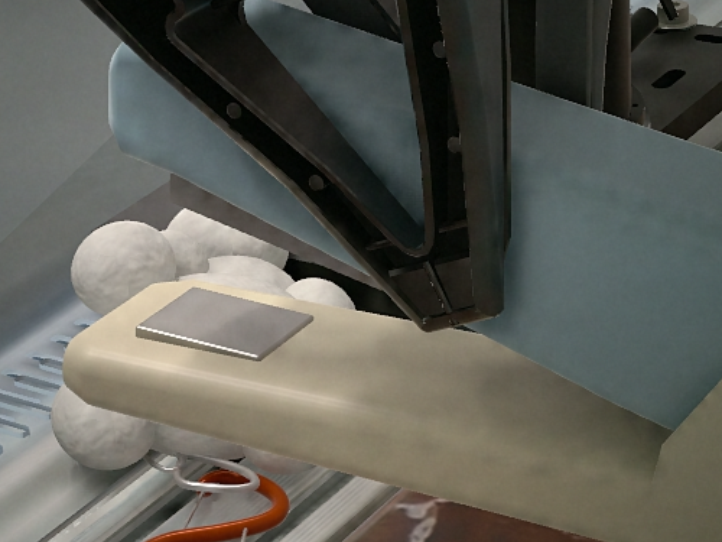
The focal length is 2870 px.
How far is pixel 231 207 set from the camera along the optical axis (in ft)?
1.53

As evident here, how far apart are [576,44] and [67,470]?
0.30m

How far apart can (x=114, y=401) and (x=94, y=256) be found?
0.24 m

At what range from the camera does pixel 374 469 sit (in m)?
0.46

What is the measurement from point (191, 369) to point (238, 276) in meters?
0.26

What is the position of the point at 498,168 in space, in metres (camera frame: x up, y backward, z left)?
(0.015, -0.429, -0.021)

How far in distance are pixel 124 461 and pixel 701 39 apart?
0.925 ft

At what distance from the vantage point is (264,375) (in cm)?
46.9

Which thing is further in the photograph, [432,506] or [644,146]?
[432,506]

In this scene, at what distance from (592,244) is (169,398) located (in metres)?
0.08

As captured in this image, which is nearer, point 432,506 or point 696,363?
point 696,363

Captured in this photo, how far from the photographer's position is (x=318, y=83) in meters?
0.45

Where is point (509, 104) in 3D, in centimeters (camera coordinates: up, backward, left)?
(2.5, -42.8, -2.2)

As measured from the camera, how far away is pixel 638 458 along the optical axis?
439 mm

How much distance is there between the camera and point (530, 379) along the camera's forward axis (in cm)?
46.7

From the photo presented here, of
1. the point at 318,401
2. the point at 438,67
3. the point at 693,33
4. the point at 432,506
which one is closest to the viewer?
the point at 438,67

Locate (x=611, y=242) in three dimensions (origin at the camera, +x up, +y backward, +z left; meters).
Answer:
(0.004, -0.429, -0.037)

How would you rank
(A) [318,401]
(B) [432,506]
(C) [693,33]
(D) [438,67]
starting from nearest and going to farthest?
1. (D) [438,67]
2. (A) [318,401]
3. (B) [432,506]
4. (C) [693,33]

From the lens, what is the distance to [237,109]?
0.43 metres

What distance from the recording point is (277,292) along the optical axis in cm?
72.7

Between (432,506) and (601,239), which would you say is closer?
(601,239)

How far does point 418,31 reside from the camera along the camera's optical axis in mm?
416

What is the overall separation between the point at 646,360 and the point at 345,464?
2.20 inches
